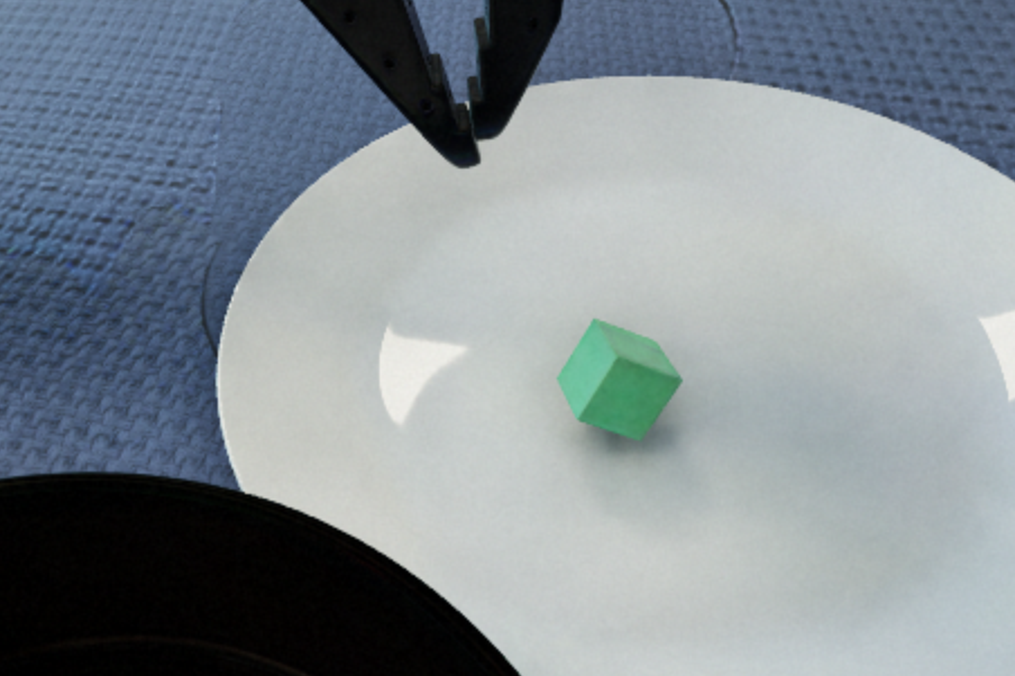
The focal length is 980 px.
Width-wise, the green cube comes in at 3 centimeters.
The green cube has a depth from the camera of 24 centimeters.
